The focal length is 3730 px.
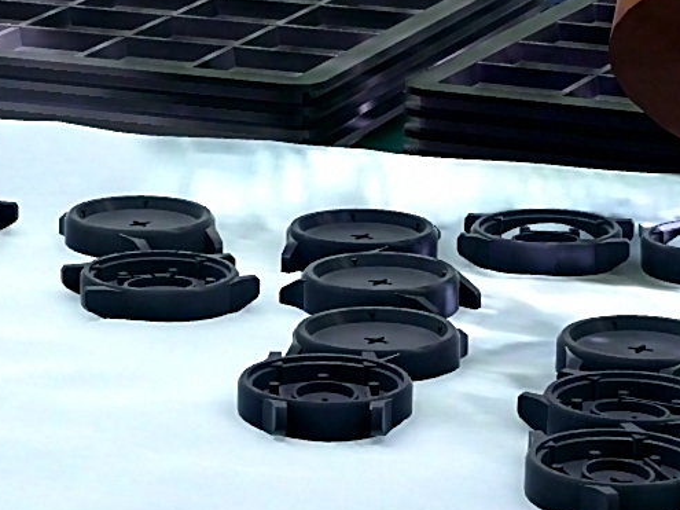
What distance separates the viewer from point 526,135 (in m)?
1.751

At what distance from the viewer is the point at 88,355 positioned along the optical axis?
1083 millimetres

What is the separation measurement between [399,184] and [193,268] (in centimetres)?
10.9

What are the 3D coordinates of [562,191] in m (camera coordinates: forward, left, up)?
(1.233, -0.073, 0.021)

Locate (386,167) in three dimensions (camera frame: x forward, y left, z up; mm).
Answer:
(1248, -16, 29)

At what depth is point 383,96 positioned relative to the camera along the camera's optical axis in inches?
72.45

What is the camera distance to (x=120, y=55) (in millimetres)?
1847

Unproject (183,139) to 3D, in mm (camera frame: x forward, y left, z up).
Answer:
(1272, 53, 39)

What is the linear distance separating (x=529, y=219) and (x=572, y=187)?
0.081 feet

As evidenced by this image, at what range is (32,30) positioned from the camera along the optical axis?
187.2 cm

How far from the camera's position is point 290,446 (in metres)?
1.004

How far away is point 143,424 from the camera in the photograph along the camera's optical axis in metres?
1.019

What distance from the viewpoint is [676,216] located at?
3.993 feet

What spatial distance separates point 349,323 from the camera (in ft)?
3.602

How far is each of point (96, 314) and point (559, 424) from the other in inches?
6.89
